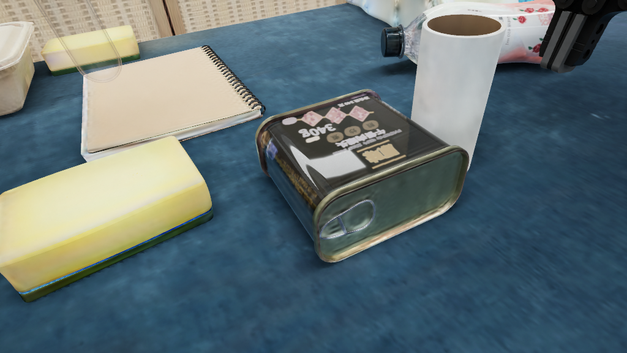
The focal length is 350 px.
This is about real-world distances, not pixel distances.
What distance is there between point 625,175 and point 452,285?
160 millimetres

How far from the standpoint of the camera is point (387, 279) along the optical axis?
0.611 ft

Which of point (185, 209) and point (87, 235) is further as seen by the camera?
point (185, 209)

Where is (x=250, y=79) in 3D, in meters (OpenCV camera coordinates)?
(-0.071, -0.110, 0.402)

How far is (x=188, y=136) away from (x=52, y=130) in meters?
0.14

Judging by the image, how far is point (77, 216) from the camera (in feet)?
0.63

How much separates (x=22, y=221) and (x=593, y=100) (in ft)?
1.43

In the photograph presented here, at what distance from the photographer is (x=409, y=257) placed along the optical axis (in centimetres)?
19.7

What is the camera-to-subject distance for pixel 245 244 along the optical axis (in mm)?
211

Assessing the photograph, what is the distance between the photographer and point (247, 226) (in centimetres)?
22.3

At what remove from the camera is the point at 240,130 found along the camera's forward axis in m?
0.32

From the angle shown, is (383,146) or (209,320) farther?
(383,146)

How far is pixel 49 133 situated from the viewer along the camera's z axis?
334 mm

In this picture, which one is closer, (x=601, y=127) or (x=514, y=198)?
(x=514, y=198)

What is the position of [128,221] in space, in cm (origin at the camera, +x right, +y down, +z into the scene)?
(-10.2, 2.5, 19.6)

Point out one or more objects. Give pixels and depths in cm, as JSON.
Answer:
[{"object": "black meat tin", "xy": [345, 157], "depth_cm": 19.4}]

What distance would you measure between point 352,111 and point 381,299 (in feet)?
0.39

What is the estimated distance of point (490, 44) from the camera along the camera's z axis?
0.19 metres
